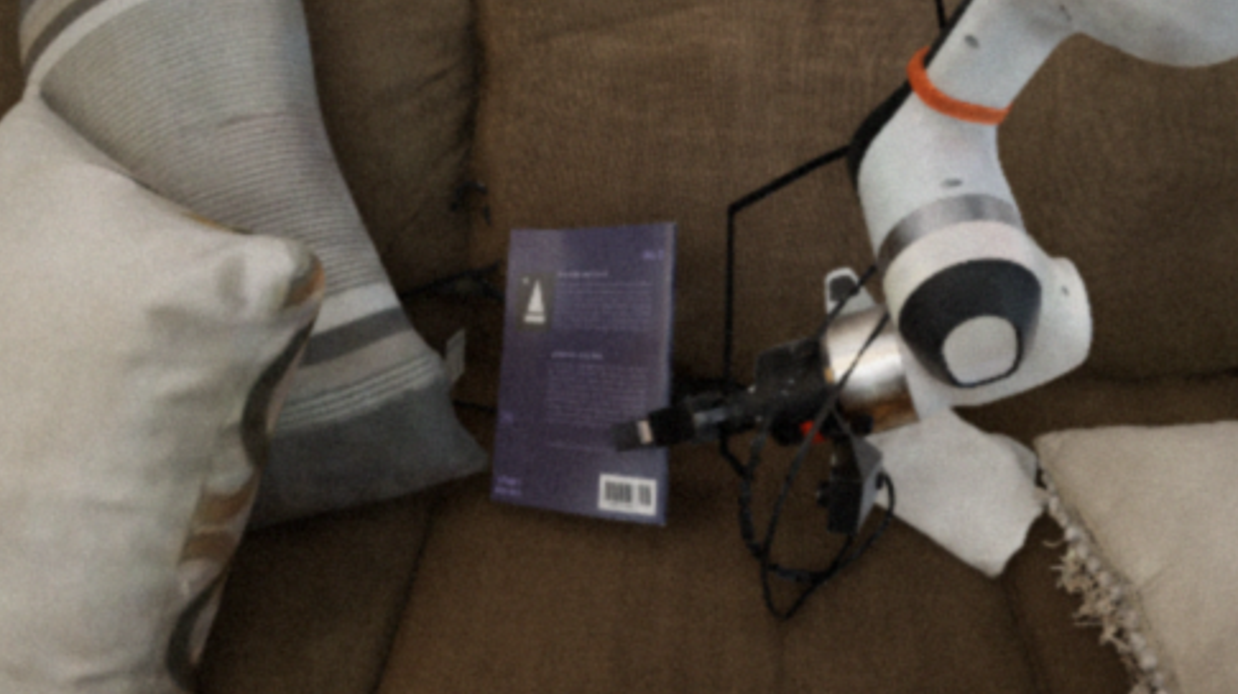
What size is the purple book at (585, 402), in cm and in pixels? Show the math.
Actual span ≈ 23.3 cm
Edge pixels: (578, 512), (598, 227)
Span in pixels = √((598 - 578)² + (512 - 227)²) = 286 px
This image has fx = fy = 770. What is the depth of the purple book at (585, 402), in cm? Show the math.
Distance from the camera = focal length · actual span / span in pixels = 770 · 23.3 / 286 = 62.7 cm
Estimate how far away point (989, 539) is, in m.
0.60
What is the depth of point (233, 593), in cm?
52.6
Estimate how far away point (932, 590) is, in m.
0.58
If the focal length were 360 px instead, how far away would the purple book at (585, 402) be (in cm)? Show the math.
Distance from the camera = focal length · actual span / span in pixels = 360 · 23.3 / 286 = 29.3 cm
